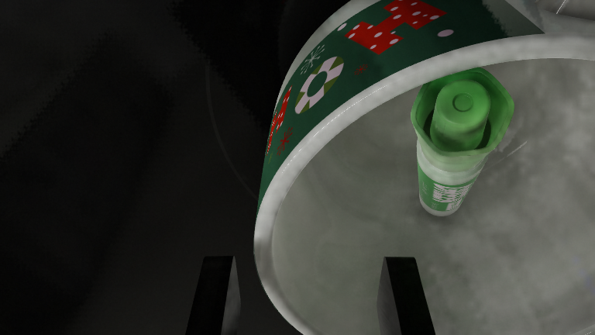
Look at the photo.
### How much distance separates the camera from pixel (96, 170)? Tell me briefly.
Pixel (96, 170) appears at a camera distance of 9 inches.

### How far into the scene is pixel (188, 115), counting from the camera? Tell me briefly.
Pixel (188, 115) sits 8 inches from the camera.

### What depth would a depth sensor at the camera report for pixel (300, 53)? Tell me briefly.
The camera sees pixel (300, 53) at a depth of 6 inches.

